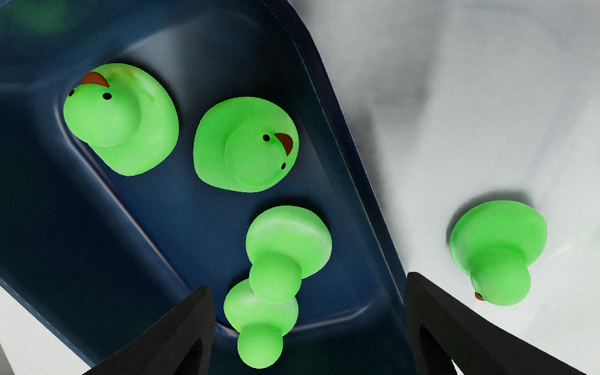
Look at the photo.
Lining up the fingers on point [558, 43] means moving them 11 centimetres to the right and 6 centimetres up.
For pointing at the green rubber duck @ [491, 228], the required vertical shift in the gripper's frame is down.
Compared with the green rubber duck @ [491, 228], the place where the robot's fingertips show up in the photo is lower.
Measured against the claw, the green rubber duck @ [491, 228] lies right.
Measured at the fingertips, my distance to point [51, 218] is 15 centimetres.
